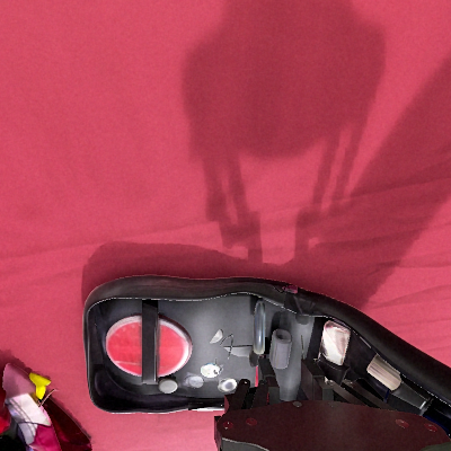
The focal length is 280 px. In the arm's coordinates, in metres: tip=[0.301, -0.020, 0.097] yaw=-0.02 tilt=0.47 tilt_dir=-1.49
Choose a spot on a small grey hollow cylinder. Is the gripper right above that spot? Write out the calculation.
Small grey hollow cylinder: pixel (281, 357)
Going straight down, the gripper lands at: (281, 359)
Gap right in the image ≈ 0.000 m
Gap up in the image ≈ 0.002 m
Image right, in the arm's axes = (cos(yaw), sin(yaw)) = (cos(-0.02), sin(-0.02)) = (1.000, -0.020)
Image up, in the arm's axes = (-sin(yaw), cos(yaw)) = (0.020, 1.000)
Move = gap right × image right + gap up × image up = 0.000 × (1.000, -0.020) + 0.002 × (0.020, 1.000) = (0.000, 0.002) m
Target = tip + move = (0.301, -0.020) + (0.000, 0.002) = (0.301, -0.018) m
Distance to move = √(0.000² + 0.002²) = 0.002 m
Lined up (within 0.02 m)? 0.002 < 0.02, so yes
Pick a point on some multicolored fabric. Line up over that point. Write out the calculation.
Multicolored fabric: pixel (24, 398)
Going straight down, the gripper lands at: (281, 359)
Gap right in the image ≈ -0.184 m
Gap up in the image ≈ -0.039 m
Image right, in the arm's axes = (cos(yaw), sin(yaw)) = (cos(-0.02), sin(-0.02)) = (1.000, -0.020)
Image up, in the arm's axes = (-sin(yaw), cos(yaw)) = (0.020, 1.000)
Move = gap right × image right + gap up × image up = -0.184 × (1.000, -0.020) + (-0.039) × (0.020, 1.000) = (-0.185, -0.035) m
Target = tip + move = (0.301, -0.020) + (-0.185, -0.035) = (0.116, -0.055) m
Distance to move = √((-0.185)² + (-0.035)²) = 0.188 m
Lined up before moving (within 0.02 m)? 0.188 ≥ 0.02, so no
